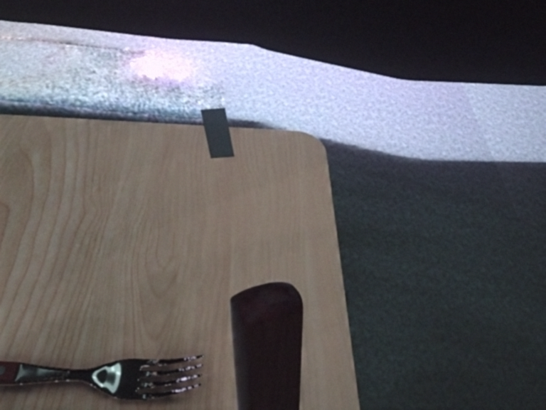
Question: Find the distance between the point at [451, 40] and the camera.
Answer: ~114.2 cm

Question: Find the distance between the point at [16, 161] and the camera.
Answer: ~37.0 cm

Question: Find the distance between the point at [129, 261] and the camera.
Answer: ~32.5 cm

Question: Find the distance between the point at [57, 72] and the camera.
Answer: ~136.5 cm

